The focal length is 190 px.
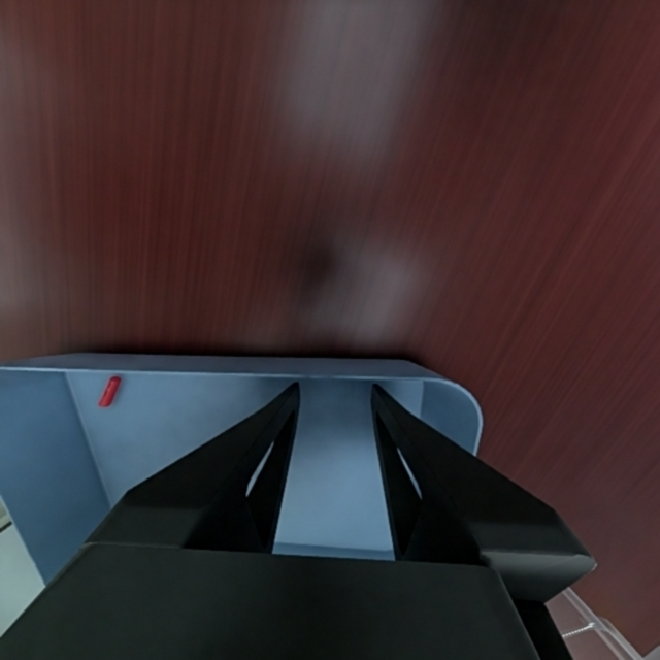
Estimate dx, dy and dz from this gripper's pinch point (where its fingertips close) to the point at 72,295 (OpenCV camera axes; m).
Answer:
(-0.173, -0.058, 0.014)

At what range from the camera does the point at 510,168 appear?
9.8 cm

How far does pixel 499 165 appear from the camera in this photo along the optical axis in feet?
0.322

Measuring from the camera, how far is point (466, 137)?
9.6 cm

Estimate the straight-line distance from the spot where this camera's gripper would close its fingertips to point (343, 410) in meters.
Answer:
0.030

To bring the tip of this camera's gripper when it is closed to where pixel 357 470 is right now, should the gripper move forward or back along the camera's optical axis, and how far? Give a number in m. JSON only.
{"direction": "forward", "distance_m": 0.032}

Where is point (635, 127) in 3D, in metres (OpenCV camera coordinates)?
(0.146, -0.097, 0.092)

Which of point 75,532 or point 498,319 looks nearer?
point 498,319

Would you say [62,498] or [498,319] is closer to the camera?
[498,319]

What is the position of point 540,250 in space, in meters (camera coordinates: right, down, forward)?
(0.116, -0.044, 0.106)

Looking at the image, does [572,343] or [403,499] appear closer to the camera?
[403,499]

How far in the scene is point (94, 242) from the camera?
4.65 inches

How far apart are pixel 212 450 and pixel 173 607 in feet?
0.090

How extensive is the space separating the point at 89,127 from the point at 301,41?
120 millimetres

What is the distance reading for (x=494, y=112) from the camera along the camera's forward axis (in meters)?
0.094

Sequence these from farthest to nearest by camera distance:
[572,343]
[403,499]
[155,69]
[572,343] → [155,69] → [403,499]

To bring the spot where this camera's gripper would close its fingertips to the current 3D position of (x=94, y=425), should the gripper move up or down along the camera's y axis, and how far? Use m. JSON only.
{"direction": "down", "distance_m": 0.037}

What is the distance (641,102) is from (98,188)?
0.921ft

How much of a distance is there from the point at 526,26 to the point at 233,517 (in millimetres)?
216

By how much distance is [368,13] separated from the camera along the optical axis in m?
0.088

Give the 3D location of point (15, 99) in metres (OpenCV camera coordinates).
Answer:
(-0.168, -0.123, 0.103)

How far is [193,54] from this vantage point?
0.094 m

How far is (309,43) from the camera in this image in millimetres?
91

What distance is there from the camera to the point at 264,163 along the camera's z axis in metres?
0.104

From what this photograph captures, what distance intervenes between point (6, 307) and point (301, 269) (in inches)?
8.08

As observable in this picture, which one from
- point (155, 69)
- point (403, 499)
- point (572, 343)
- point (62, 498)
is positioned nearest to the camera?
point (403, 499)

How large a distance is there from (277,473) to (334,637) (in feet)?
0.214
